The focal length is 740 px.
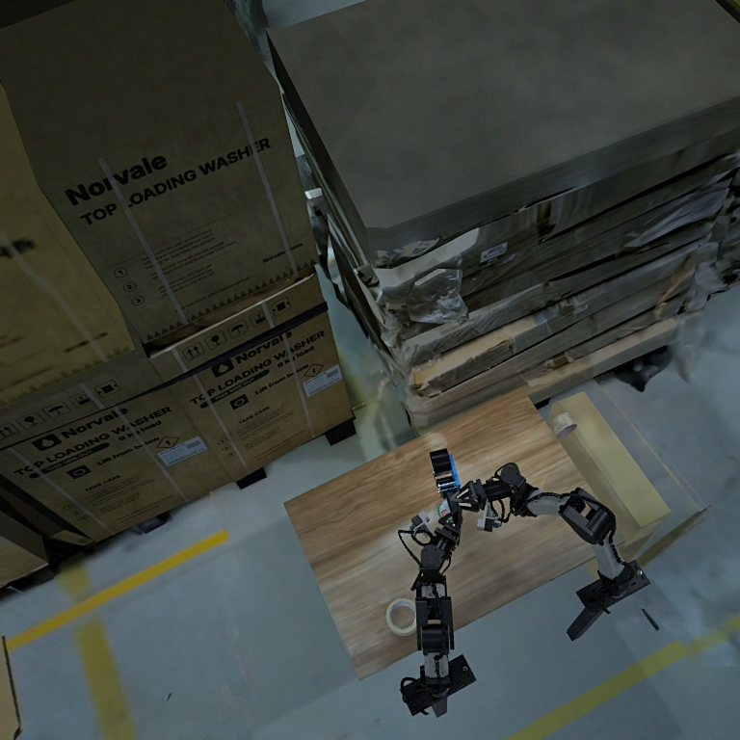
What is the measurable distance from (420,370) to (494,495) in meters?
0.698

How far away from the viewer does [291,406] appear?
294.2 centimetres

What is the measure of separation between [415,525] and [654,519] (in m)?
0.784

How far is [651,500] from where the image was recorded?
2.365 m

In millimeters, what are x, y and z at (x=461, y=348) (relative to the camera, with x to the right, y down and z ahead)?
(340, -81, 2747)

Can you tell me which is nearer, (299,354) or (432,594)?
(432,594)

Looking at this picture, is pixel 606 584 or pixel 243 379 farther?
pixel 243 379

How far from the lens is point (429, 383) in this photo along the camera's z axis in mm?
2731

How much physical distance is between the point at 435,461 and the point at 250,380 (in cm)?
80.1

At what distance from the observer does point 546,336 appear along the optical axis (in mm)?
2835

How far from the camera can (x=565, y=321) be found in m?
2.795

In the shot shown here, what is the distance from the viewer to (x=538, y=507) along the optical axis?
209.0cm

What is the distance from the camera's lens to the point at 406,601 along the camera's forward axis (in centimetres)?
221.4

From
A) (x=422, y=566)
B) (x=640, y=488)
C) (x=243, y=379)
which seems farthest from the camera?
(x=243, y=379)

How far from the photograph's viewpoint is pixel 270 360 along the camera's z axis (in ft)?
8.594

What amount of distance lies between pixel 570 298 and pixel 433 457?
0.932m

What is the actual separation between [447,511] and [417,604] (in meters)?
0.577

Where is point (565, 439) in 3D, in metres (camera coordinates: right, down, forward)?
(0.691, 0.247, 2.609)

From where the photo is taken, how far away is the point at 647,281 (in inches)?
111.24

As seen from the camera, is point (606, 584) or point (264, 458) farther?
point (264, 458)

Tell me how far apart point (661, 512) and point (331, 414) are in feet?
4.592

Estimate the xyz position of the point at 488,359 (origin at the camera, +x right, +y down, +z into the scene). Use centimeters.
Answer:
(44.5, -3.8, 277.9)

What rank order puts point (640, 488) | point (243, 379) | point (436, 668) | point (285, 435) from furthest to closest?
point (285, 435)
point (243, 379)
point (640, 488)
point (436, 668)
